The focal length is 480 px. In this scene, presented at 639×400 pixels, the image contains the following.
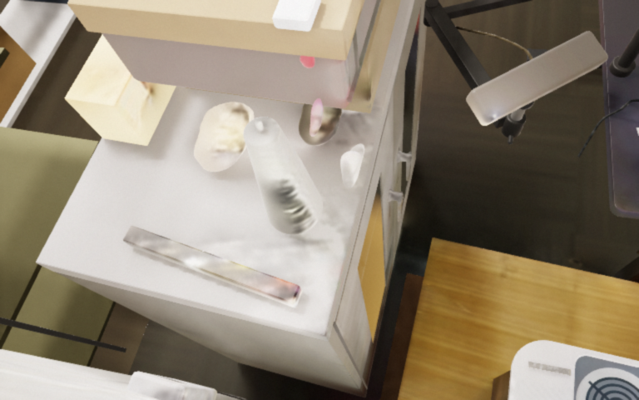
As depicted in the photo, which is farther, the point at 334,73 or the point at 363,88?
the point at 363,88

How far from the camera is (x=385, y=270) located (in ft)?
4.651

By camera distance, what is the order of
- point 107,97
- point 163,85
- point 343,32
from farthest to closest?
point 163,85
point 107,97
point 343,32

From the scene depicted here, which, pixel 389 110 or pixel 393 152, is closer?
pixel 389 110

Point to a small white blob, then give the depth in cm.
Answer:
(354, 160), 65.1 cm

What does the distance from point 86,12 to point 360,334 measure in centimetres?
79.7

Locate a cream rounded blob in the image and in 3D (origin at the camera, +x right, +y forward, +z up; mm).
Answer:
(211, 151), at (-161, 715, 73)

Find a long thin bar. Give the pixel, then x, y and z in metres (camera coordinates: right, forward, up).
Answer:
(284,290), at (-0.045, 0.622, -0.117)

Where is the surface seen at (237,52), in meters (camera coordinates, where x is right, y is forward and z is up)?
(-0.098, 0.570, 0.176)

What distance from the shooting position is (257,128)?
1.698 feet

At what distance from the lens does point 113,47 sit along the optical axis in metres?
0.628

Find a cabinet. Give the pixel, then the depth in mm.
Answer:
(370, 294), 1138 mm

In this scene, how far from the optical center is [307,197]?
62.9 centimetres

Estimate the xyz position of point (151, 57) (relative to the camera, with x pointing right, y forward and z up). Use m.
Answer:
(-0.219, 0.625, 0.187)

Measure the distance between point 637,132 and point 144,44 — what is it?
96.6cm

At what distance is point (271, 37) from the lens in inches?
20.11

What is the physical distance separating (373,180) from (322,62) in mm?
295

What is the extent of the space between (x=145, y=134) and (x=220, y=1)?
1.092ft

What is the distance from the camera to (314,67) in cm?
55.9

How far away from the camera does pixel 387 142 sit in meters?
0.897

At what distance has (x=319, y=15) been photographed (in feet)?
1.600
